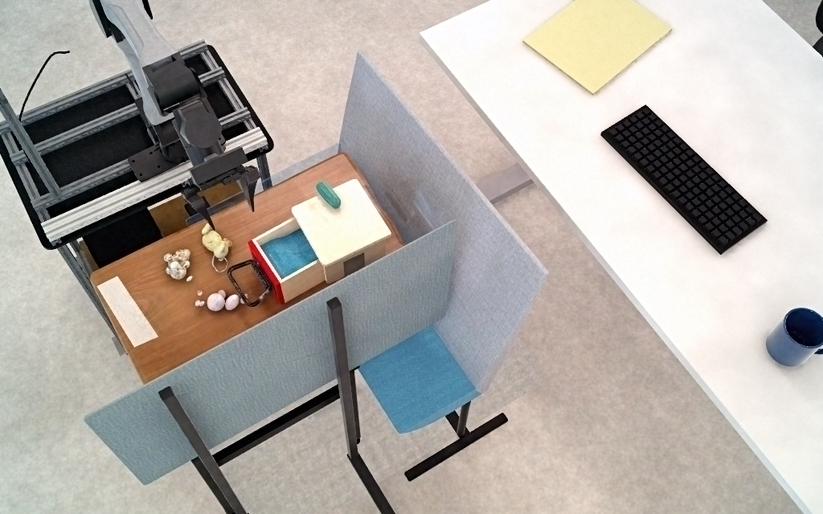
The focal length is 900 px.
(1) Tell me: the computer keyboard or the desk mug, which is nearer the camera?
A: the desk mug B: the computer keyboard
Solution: A
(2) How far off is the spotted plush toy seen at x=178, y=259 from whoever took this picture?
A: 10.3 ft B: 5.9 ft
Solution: B
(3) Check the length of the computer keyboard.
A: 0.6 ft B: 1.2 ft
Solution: B
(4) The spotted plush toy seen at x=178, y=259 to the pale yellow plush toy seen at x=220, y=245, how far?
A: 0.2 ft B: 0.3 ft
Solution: B
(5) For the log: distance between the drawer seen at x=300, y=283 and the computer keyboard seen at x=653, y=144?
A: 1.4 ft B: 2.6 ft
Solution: B
